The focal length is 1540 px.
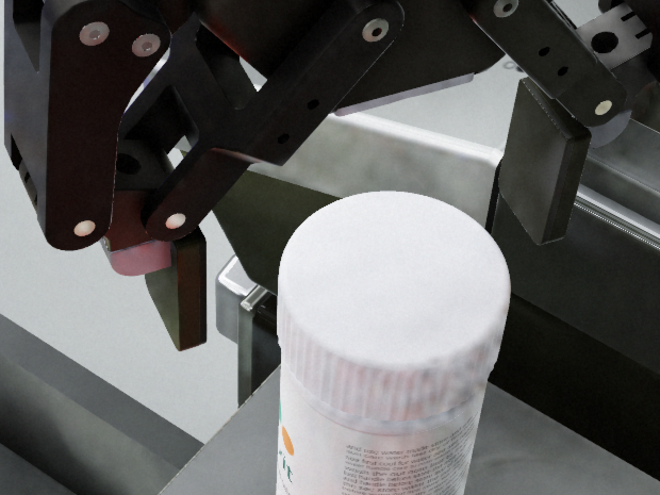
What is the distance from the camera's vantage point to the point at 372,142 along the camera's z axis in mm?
447

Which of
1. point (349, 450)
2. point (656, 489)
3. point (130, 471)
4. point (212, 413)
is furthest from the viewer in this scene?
point (212, 413)

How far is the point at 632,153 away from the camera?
410 mm

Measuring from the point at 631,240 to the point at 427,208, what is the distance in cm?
7.4

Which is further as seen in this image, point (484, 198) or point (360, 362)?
point (484, 198)

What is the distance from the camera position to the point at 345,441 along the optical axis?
1.176ft

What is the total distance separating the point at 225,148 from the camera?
284 millimetres

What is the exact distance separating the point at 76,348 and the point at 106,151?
4.171 ft

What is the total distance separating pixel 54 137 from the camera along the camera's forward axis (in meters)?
0.266

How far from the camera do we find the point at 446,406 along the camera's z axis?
1.140 ft

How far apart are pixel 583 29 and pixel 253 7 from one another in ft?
0.319

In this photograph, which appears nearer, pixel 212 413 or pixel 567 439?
pixel 567 439

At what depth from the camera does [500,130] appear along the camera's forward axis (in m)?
0.428

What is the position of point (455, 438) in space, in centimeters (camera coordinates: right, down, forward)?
(3.0, 4.5, 36.5)

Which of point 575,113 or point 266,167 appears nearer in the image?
point 575,113

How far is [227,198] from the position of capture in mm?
515

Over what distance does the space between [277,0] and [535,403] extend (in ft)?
0.794

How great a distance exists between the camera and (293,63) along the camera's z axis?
0.905ft

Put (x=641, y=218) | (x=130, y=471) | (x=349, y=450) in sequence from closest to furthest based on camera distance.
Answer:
(x=349, y=450) < (x=641, y=218) < (x=130, y=471)

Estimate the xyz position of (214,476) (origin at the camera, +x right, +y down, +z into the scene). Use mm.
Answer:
(-33, 65, 441)

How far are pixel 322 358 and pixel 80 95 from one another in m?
0.100

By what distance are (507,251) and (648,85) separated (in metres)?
0.061

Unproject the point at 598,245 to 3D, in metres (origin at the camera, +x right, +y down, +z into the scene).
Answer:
(0.073, -0.001, 0.416)
